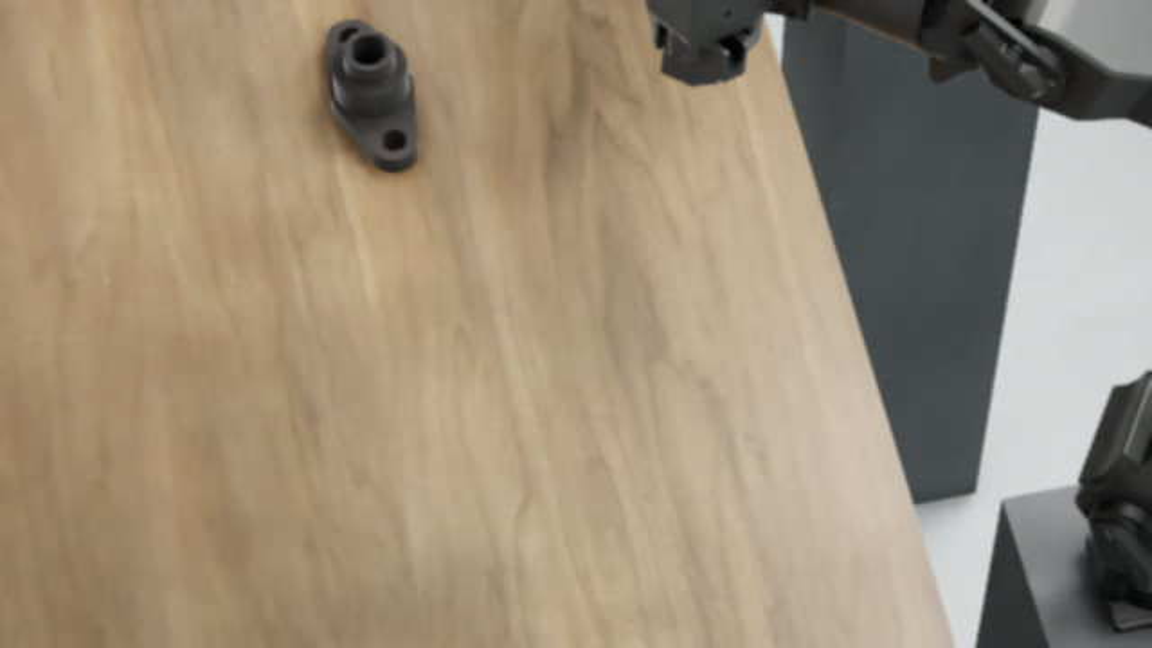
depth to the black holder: 7 feet
